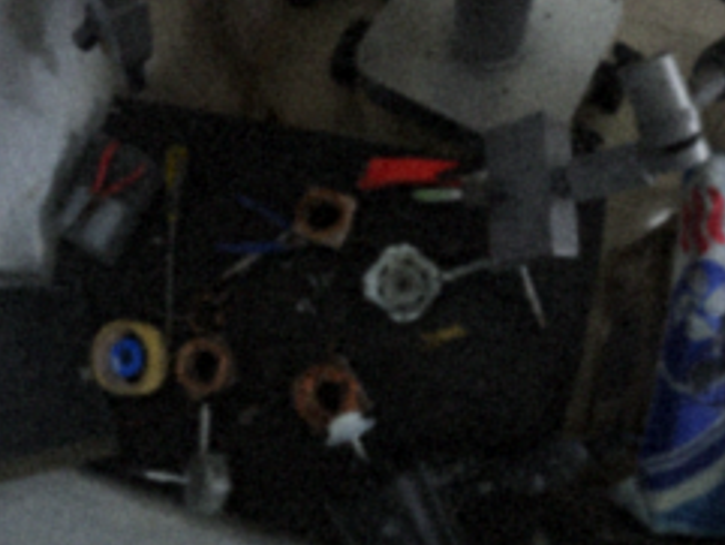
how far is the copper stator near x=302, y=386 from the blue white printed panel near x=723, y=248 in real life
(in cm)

about 60.1 centimeters

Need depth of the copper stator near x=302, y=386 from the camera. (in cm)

about 74.7 centimeters

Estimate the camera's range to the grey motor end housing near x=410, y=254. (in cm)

about 79.8 centimeters

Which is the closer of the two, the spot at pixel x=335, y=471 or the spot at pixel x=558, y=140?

the spot at pixel x=558, y=140

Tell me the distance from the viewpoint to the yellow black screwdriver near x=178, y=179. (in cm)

about 84.2 centimeters

